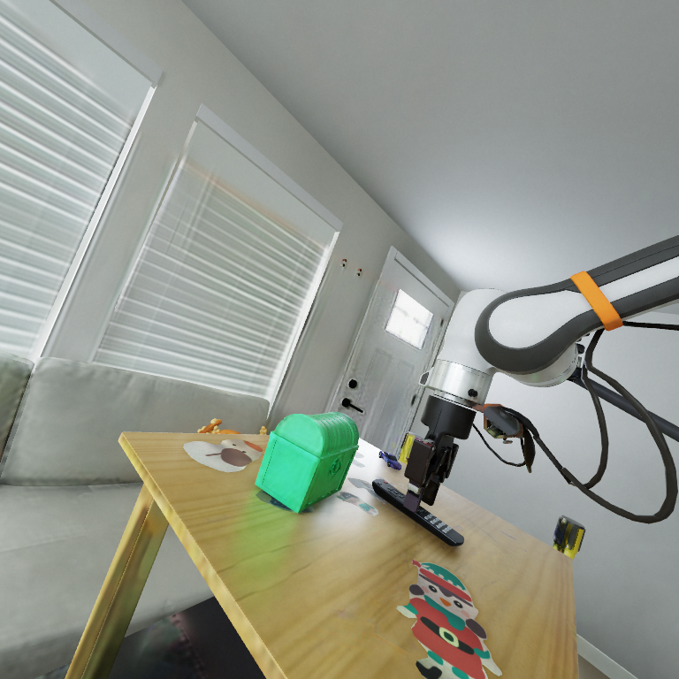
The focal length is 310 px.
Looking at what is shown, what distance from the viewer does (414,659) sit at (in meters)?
0.232

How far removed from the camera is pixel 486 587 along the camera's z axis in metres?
0.365

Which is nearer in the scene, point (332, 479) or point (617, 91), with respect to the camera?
point (332, 479)

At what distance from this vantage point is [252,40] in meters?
1.239

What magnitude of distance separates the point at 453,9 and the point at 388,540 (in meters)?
1.343

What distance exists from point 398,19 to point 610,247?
1.524 meters

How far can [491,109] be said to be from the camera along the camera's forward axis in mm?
1150

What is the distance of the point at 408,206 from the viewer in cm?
199.4

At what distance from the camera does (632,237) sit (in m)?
1.521

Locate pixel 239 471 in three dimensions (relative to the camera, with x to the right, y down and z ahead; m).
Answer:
(-0.136, 0.179, 0.418)

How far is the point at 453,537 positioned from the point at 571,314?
331 millimetres

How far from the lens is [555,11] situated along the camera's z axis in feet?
2.695

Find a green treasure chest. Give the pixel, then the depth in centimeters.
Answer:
[318,460], 36.6 centimeters

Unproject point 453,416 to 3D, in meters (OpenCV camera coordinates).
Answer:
(0.169, 0.114, 0.456)

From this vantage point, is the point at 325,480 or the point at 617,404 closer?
the point at 325,480

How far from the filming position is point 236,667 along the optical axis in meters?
0.676

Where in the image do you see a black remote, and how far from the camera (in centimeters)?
(434, 524), 44.7 centimeters

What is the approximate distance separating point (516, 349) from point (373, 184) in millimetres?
1829

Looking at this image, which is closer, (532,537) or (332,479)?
(332,479)
